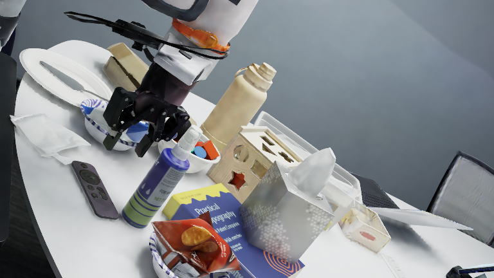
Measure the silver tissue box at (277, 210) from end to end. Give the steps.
Physical span ≈ 15.3 cm
Opposite edges: (252, 191), (315, 239)
Span in the image = √((315 - 252)² + (239 - 191)²) = 79 px
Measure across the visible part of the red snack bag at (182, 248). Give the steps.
Physical span ≈ 10.1 cm
Opposite edges: (158, 253), (224, 240)
Span in the image = √((224 - 158)² + (253 - 240)²) = 67 px
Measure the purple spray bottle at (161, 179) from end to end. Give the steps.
Physical span ≈ 16.0 cm
Opposite edges: (130, 225), (183, 148)
Span in the image = √((183 - 130)² + (225 - 148)²) = 93 px
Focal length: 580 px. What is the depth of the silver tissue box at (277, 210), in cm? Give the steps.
Distance = focal length · physical span / span in the image = 580 · 15.3 / 79 = 112.3 cm
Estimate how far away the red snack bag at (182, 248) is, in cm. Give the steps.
Distance = focal length · physical span / span in the image = 580 · 10.1 / 67 = 87.4 cm
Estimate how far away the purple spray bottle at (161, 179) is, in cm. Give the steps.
Distance = focal length · physical span / span in the image = 580 · 16.0 / 93 = 99.8 cm
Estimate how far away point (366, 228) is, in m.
1.54
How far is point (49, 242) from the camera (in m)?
0.80
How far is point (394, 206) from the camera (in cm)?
207.2
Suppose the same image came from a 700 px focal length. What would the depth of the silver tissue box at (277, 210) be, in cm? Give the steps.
Distance = focal length · physical span / span in the image = 700 · 15.3 / 79 = 135.6 cm
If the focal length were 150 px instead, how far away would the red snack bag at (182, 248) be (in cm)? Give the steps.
Distance = focal length · physical span / span in the image = 150 · 10.1 / 67 = 22.6 cm
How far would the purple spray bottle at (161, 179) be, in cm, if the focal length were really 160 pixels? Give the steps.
Distance = focal length · physical span / span in the image = 160 · 16.0 / 93 = 27.5 cm
